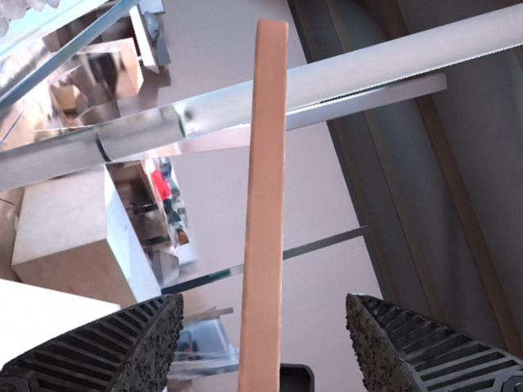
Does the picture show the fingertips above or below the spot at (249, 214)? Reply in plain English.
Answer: In the picture, the fingertips are below the spot at (249, 214).
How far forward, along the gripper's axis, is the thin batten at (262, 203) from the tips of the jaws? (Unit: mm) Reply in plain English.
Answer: The remaining forward travel before the fingers are even with the thin batten at (262, 203) is 34 millimetres.
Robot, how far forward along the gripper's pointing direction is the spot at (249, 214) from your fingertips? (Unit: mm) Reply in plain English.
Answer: The forward distance from the fingertips along the gripper's pointing direction to the spot at (249, 214) is 32 millimetres.
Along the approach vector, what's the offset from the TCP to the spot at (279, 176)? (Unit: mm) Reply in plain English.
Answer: The remaining forward travel before the fingers are even with the spot at (279, 176) is 41 millimetres.
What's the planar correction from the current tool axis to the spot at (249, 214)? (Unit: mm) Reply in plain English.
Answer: The alignment correction needed for the spot at (249, 214) in the tool frame is 5 millimetres left and 16 millimetres up.
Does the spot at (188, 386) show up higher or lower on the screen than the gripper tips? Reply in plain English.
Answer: In the image, the spot at (188, 386) appears lower than the gripper tips.
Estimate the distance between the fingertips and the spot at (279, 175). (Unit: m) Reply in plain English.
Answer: The distance separating the spot at (279, 175) from the fingertips is 0.050 metres.
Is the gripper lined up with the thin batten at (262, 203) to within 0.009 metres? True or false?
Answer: False.
